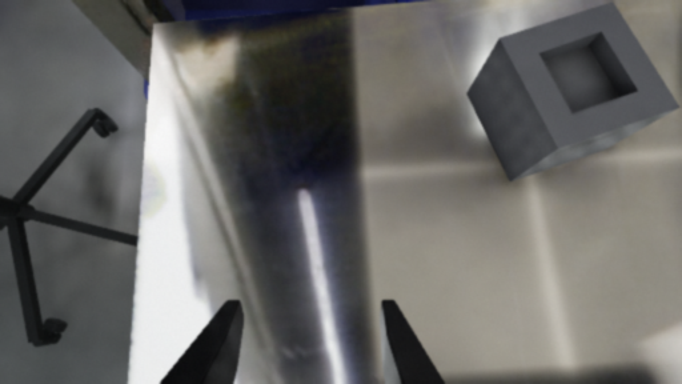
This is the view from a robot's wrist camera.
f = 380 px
sensor-to-pixel [490, 88] distance ... 12.2 in
measured depth of pixel [127, 259] ... 43.3 in
range to pixel [101, 211] ... 44.8 in
pixel [80, 88] camera depth ... 49.1 in
foreground pick, pixel [0, 114] vs pixel [630, 72] ... Pixel [630, 72]
pixel [127, 259] to pixel [80, 88] dist ... 23.4 in
